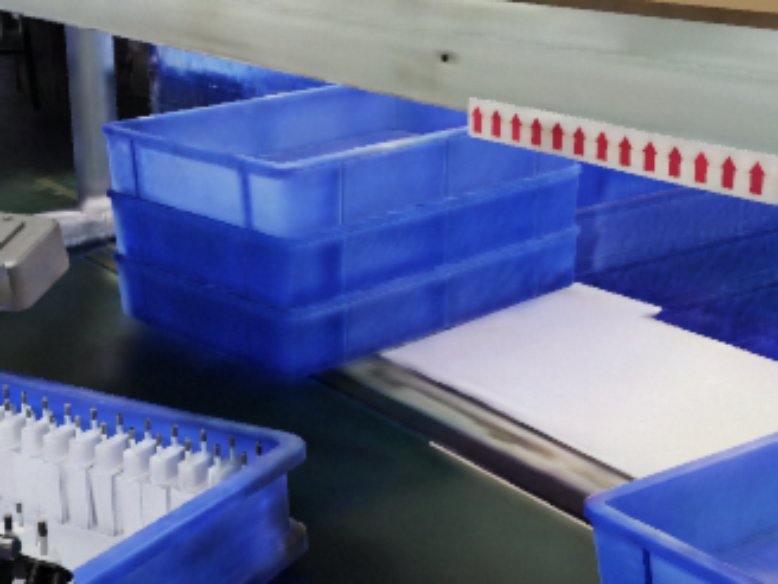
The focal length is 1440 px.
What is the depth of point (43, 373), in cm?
142.4
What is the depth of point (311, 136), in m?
1.699
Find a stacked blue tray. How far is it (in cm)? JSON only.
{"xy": [508, 210], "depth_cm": 151.3}
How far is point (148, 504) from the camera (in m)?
1.028
